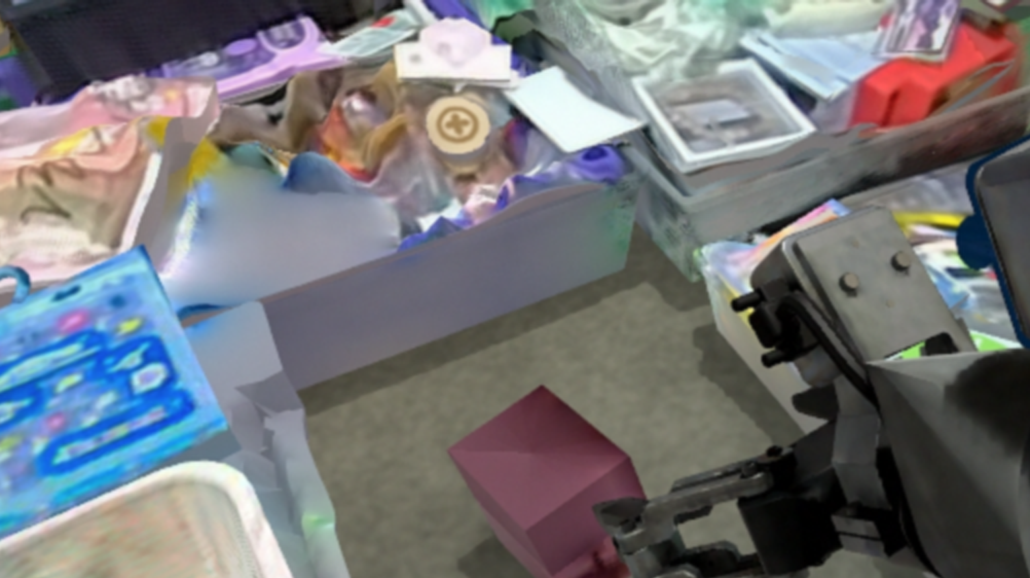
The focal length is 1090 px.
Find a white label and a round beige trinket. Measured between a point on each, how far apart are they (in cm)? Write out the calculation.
White label: at (546, 98), depth ≈ 71.8 cm
Round beige trinket: at (462, 123), depth ≈ 70.2 cm
Offset across the image ≈ 5.7 cm
Depth offset = 71.8 - 70.2 = 1.6 cm
Distance = √(offset across the image² + depth offset²) = √(5.7² + 1.6²) = 5.9 cm
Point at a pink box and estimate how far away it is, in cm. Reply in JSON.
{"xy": [548, 526], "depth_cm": 48.6}
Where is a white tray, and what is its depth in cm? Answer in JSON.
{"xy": [211, 553], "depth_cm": 36.8}
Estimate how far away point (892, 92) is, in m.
0.704
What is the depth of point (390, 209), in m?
0.691
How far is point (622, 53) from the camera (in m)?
0.717
